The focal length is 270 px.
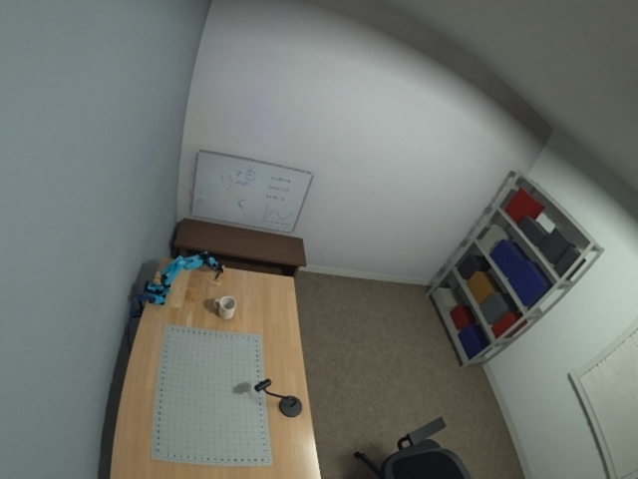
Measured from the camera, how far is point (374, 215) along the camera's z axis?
240.7 cm

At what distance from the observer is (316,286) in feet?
8.623

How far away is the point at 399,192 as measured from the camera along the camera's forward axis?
227.8 cm

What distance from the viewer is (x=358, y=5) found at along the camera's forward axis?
1.265m

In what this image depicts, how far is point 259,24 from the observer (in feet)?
4.211

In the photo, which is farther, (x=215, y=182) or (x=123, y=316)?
(x=215, y=182)

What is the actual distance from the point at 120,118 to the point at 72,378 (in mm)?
858

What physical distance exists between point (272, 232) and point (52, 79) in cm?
208.9

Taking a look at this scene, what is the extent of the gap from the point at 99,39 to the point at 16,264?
56.5 cm

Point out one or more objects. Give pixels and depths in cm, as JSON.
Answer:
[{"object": "cutting mat", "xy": [190, 384], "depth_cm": 92.0}, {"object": "white mug", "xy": [226, 300], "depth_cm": 122.9}]

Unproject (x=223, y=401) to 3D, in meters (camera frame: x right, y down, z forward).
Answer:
(-0.380, 0.647, 0.920)

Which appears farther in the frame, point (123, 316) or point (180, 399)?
point (123, 316)

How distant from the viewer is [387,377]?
2.075 m

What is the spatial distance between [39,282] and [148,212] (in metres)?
0.950

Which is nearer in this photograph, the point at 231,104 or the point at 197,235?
the point at 231,104

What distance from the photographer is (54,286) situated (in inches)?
18.44

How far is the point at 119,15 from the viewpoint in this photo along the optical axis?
0.422m

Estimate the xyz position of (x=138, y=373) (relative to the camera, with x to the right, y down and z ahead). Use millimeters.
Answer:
(-735, 545, 853)
